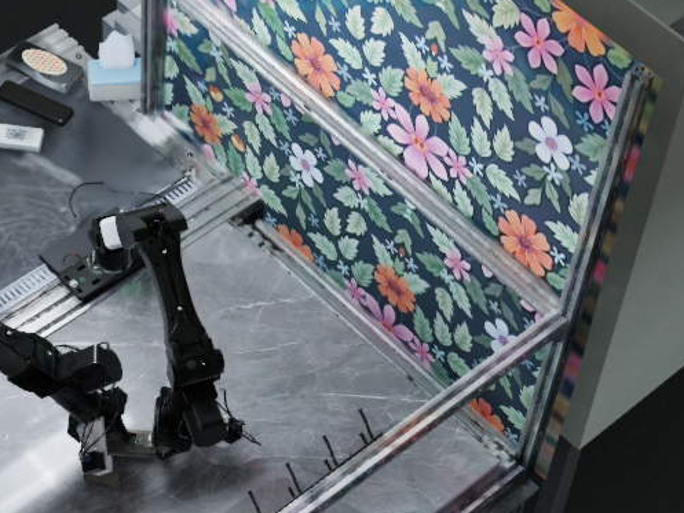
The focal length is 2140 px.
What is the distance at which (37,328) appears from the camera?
3808 millimetres

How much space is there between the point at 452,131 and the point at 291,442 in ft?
2.083

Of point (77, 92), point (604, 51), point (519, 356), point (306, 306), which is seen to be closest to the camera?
point (604, 51)

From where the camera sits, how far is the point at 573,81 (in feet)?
10.332

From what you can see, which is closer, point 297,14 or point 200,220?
point 297,14

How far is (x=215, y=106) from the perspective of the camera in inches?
157.48

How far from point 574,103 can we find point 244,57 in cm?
78.2

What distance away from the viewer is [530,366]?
3.629 m

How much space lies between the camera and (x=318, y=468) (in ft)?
12.039

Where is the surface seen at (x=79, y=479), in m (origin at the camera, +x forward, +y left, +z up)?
(3.617, 0.444, -0.377)

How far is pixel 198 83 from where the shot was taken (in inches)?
157.51

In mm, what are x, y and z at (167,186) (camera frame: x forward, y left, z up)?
(4037, 329, 132)

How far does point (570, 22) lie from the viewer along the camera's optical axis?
308.9cm

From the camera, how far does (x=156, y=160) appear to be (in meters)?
4.076

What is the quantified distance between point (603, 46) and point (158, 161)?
4.103 ft

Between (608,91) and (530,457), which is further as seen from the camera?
(530,457)

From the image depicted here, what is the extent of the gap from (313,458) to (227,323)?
0.323m

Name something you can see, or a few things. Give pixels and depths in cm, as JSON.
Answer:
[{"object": "black rounded block", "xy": [48, 105], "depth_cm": 412.1}, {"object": "tissue box", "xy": [123, 80], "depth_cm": 412.3}, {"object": "long white box", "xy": [21, 142], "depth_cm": 405.3}]
